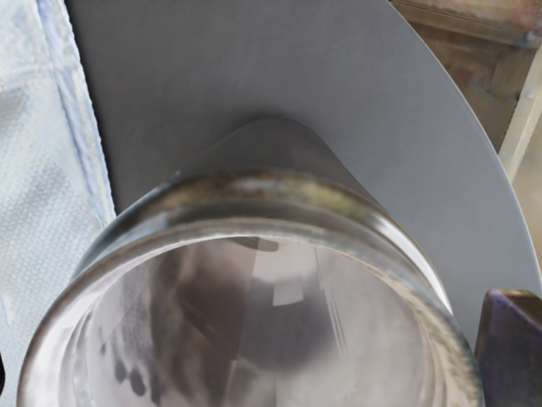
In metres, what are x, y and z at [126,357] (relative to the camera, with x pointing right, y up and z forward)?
(-0.038, -0.040, 0.098)

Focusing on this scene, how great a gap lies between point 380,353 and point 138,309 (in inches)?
2.80

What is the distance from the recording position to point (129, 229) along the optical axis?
0.063 metres

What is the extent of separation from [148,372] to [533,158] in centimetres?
102.9

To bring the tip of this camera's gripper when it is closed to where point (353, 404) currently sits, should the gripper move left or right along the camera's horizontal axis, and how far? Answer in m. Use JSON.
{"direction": "right", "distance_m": 0.029}

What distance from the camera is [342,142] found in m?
0.255

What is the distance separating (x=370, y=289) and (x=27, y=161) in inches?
9.53

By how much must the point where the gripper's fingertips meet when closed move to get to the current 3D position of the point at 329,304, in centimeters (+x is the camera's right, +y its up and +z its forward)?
(3.0, -2.2, 7.4)

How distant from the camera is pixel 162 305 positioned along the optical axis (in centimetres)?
12.6

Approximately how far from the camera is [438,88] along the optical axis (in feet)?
0.801

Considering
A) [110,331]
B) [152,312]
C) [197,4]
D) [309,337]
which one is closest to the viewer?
[110,331]

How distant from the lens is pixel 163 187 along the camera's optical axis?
0.068 metres

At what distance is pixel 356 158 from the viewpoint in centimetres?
25.8

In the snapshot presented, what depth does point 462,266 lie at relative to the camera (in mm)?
277

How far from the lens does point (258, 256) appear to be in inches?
8.70

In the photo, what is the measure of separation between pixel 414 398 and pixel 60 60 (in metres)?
0.268

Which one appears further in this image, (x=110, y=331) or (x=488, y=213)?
(x=488, y=213)

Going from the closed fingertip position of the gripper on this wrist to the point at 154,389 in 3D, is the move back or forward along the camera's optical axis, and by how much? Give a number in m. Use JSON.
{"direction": "forward", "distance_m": 0.023}

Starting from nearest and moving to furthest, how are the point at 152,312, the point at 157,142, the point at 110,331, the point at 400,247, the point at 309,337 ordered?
1. the point at 400,247
2. the point at 110,331
3. the point at 152,312
4. the point at 309,337
5. the point at 157,142

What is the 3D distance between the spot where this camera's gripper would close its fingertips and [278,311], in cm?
9.2

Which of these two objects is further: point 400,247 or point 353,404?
point 353,404

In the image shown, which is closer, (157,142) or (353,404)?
(353,404)

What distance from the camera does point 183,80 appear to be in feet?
0.813

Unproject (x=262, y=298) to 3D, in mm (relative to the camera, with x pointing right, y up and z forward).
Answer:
(-4, -45, 177)

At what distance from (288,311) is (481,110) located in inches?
40.06

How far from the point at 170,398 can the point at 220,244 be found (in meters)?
0.106

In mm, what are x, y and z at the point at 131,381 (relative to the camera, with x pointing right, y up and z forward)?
(-36, -46, 96)
